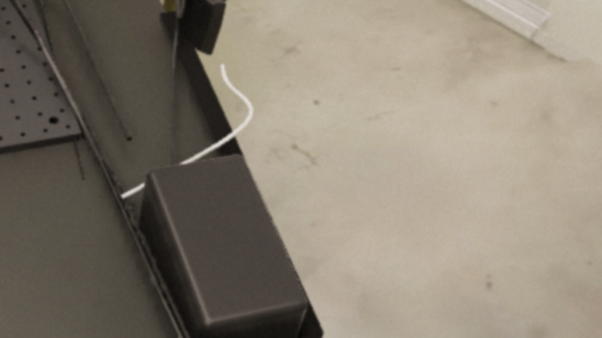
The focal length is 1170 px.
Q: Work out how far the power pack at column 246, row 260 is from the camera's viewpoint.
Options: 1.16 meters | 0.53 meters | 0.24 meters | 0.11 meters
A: 1.16 meters
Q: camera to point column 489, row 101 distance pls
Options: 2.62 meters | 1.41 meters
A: 2.62 meters
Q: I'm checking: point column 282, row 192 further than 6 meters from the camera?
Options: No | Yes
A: No
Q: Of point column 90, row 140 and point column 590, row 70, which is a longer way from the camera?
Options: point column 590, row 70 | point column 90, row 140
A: point column 590, row 70
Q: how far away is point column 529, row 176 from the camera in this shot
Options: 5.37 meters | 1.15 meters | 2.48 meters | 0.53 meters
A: 2.48 meters
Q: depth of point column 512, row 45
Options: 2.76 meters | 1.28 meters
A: 2.76 meters
